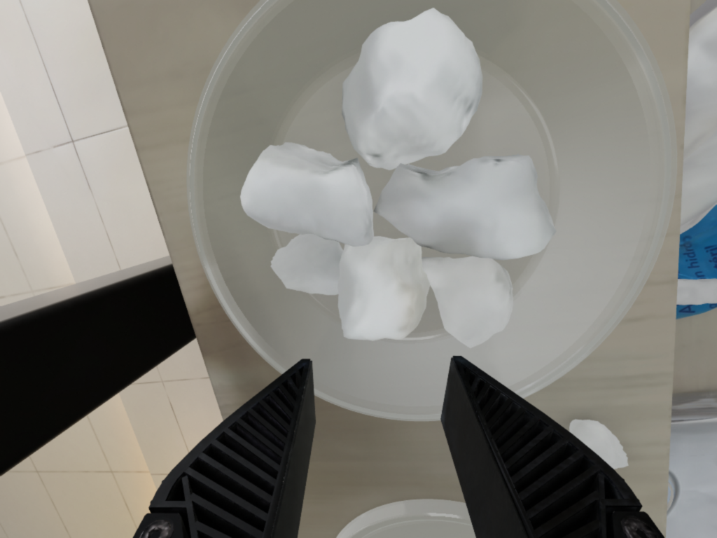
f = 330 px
> what is distance between the surface at x=613, y=450 and the surface at x=438, y=111
6.7 inches
> Find the depth of the surface at x=705, y=268.
13.8 inches
> I'm wondering how far the surface at x=705, y=268 is from the surface at x=378, y=237.
16.4 inches
> Tell me by how much the surface at x=613, y=450 is farther from the camera than the surface at x=415, y=215.
1.1 inches
> Given 6 inches, is the surface at x=438, y=111 nearer the camera than that? (yes/no)
yes
> What depth would a depth sensor at the camera report for the surface at x=502, y=225?
4.8 inches
